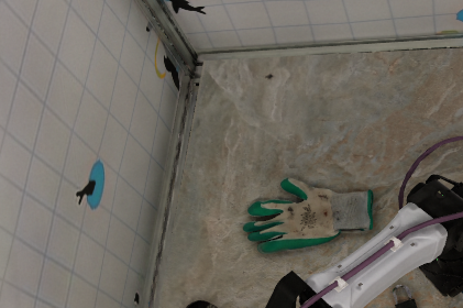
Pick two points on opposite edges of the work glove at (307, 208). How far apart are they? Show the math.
Actual size: about 11.6 cm
Endpoints: (304, 182), (313, 247)
Apparent size = sqrt((313 - 304)^2 + (247 - 182)^2) = 66 px
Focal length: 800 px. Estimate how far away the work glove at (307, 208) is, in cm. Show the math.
Depth = focal length * actual size / apparent size = 800 * 11.6 / 66 = 140.6 cm
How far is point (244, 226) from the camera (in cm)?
139.2
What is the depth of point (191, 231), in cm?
144.5
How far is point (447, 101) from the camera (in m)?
1.370
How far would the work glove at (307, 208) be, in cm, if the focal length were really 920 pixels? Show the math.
Depth = focal length * actual size / apparent size = 920 * 11.6 / 66 = 161.7 cm
